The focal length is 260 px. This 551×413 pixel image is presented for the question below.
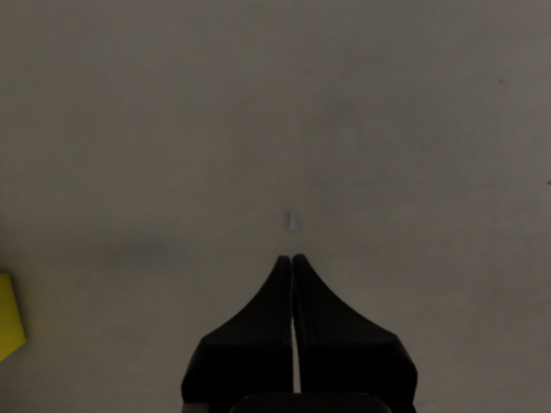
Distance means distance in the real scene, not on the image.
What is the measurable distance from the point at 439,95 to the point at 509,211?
8.5cm

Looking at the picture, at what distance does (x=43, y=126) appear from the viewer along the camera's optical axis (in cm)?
16.1

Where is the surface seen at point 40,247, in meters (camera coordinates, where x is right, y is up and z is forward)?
(-0.166, -0.029, 0.183)

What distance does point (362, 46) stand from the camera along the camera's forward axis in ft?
0.463

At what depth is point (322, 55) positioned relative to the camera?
143 mm

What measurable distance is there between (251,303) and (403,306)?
5.59 inches

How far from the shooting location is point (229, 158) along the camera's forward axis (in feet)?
0.526

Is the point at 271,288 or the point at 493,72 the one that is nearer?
the point at 271,288

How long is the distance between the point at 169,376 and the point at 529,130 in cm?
29.8

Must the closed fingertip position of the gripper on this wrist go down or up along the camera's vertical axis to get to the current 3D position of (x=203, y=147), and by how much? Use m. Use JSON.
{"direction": "up", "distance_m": 0.069}

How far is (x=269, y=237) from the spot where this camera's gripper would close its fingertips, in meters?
0.048

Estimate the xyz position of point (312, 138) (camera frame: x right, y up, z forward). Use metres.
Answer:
(0.022, 0.040, 0.155)

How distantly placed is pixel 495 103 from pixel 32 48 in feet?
0.876

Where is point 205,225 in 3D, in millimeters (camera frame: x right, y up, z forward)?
(-47, -13, 172)

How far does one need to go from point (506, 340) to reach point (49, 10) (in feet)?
1.169

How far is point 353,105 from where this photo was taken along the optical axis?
5.86 inches

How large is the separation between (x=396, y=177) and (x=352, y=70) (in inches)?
2.65

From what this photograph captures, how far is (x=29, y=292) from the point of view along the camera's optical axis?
0.193 meters

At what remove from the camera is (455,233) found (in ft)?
0.541

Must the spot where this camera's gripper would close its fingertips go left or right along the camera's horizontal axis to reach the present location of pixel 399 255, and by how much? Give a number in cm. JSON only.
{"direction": "right", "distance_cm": 7.4}

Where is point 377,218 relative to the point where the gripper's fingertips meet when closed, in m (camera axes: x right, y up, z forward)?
(0.057, 0.024, 0.038)

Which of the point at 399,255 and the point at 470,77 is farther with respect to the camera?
the point at 399,255

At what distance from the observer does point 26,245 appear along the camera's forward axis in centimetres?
18.3

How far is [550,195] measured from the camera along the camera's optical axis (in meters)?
0.156
